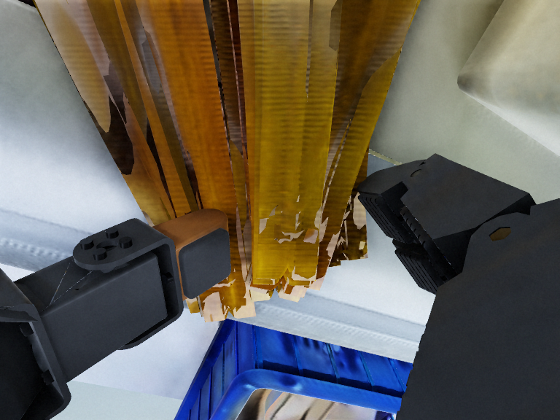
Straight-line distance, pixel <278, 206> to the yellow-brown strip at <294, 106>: 3.7 centimeters.
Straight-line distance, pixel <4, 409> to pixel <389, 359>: 53.8 centimeters.
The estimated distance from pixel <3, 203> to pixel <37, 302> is 6.9 centimeters.
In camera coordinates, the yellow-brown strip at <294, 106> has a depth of 12.5 centimeters.
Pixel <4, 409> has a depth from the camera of 9.6 centimeters.
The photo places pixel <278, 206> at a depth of 13.9 centimeters.
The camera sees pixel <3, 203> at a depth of 14.7 centimeters.
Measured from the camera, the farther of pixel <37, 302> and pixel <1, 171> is pixel <1, 171>.
